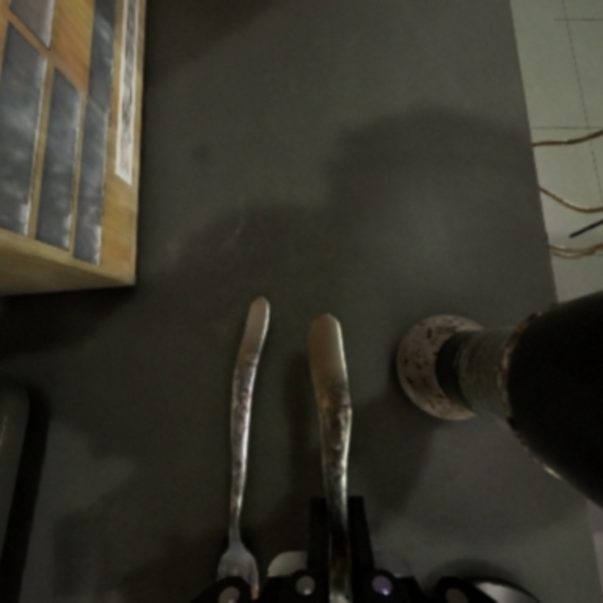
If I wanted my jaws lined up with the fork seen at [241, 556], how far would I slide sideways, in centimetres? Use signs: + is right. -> -5.1
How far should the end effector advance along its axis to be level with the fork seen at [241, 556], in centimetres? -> 3.5
